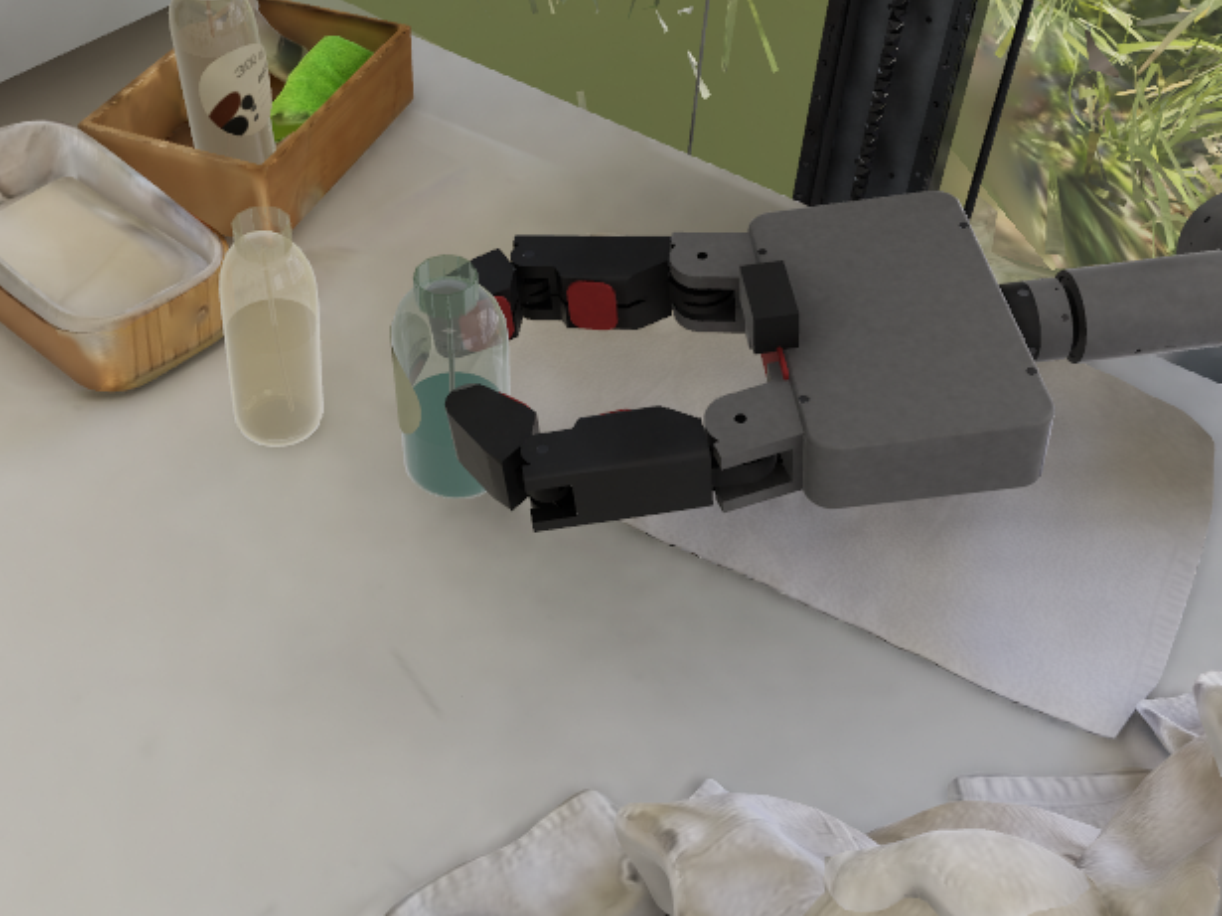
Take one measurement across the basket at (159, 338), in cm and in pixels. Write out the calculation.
Actual span ≈ 13.8 cm
Edges: (11, 329), (136, 170)
Span in the image = √((136 - 11)² + (329 - 170)²) = 202 px
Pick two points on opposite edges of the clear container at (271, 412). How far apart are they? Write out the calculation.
Actual span ≈ 5.4 cm
Edges: (224, 331), (319, 321)
Span in the image = √((319 - 224)² + (331 - 321)²) = 96 px
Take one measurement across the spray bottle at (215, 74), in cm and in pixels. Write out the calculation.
Actual span ≈ 6.2 cm
Edges: (181, 82), (268, 64)
Span in the image = √((268 - 181)² + (82 - 64)²) = 89 px
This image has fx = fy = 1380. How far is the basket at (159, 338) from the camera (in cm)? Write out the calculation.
Depth = focal length · actual span / span in the image = 1380 · 13.8 / 202 = 94.3 cm
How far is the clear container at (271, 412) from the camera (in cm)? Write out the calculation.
Depth = focal length · actual span / span in the image = 1380 · 5.4 / 96 = 77.6 cm
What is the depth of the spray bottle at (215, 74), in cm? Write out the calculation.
Depth = focal length · actual span / span in the image = 1380 · 6.2 / 89 = 96.1 cm
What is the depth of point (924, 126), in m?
1.325
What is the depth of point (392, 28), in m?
1.098
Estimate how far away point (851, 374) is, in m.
0.662
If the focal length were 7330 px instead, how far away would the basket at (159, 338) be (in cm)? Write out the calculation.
Depth = focal length · actual span / span in the image = 7330 · 13.8 / 202 = 500.8 cm
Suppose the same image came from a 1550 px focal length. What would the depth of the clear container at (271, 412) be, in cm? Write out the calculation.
Depth = focal length · actual span / span in the image = 1550 · 5.4 / 96 = 87.2 cm
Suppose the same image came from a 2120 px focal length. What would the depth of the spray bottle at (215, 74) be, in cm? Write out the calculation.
Depth = focal length · actual span / span in the image = 2120 · 6.2 / 89 = 147.7 cm
